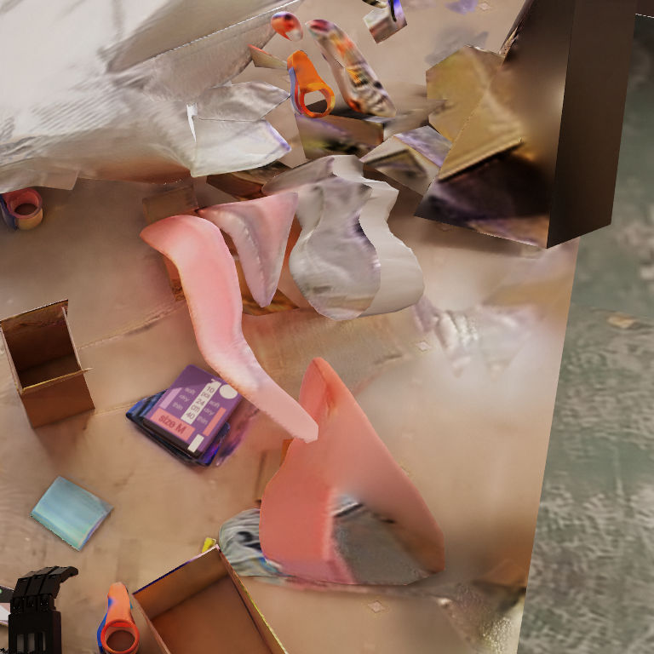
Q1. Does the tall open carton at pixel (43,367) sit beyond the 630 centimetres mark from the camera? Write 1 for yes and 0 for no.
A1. 0

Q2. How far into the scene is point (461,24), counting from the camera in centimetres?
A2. 500

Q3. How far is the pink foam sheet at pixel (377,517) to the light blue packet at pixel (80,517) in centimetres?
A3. 67

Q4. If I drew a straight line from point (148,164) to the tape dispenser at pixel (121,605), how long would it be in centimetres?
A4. 105

